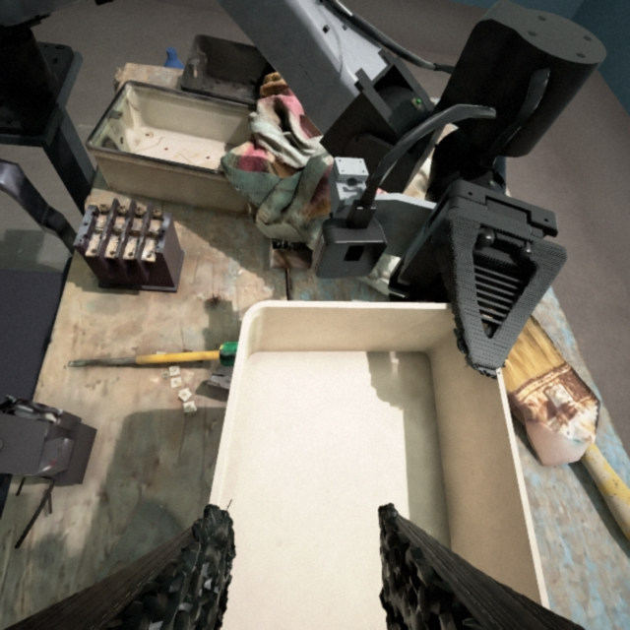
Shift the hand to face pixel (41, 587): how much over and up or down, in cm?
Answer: It needs 20.2 cm left and 17.0 cm down.
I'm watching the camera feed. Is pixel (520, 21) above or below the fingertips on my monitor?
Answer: In the picture, pixel (520, 21) is above the fingertips.
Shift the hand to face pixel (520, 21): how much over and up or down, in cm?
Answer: It needs 11.8 cm right and 20.3 cm up.
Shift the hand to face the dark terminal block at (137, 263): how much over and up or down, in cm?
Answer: It needs 16.4 cm left and 7.2 cm up.
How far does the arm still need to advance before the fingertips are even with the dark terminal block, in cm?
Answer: About 25.5 cm, forward only.
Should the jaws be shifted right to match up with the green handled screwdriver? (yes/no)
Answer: no
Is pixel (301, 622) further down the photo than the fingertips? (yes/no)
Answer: Yes.
